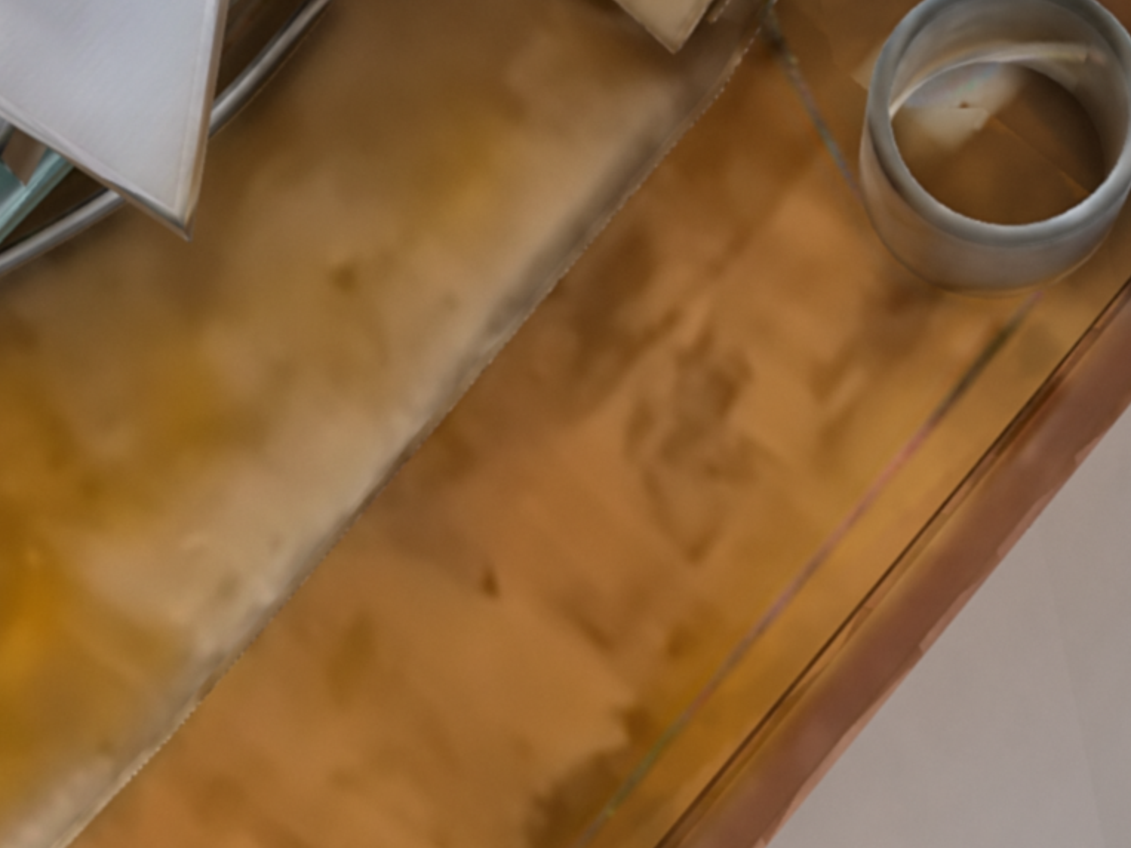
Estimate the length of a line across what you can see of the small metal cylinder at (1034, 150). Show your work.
Real span ≈ 6.4 cm
Opposite edges: (871, 78), (1127, 192)
Span in pixels = √((1127 - 871)² + (192 - 78)²) = 280 px
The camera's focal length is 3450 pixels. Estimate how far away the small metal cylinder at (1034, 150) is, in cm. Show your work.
Depth = focal length · real span / span in pixels = 3450 · 6.4 / 280 = 78.9 cm
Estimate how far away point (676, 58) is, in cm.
84.1
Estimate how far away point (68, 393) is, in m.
0.830
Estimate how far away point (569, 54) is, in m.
0.842
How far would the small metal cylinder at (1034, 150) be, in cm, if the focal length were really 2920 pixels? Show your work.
Depth = focal length · real span / span in pixels = 2920 · 6.4 / 280 = 66.7 cm
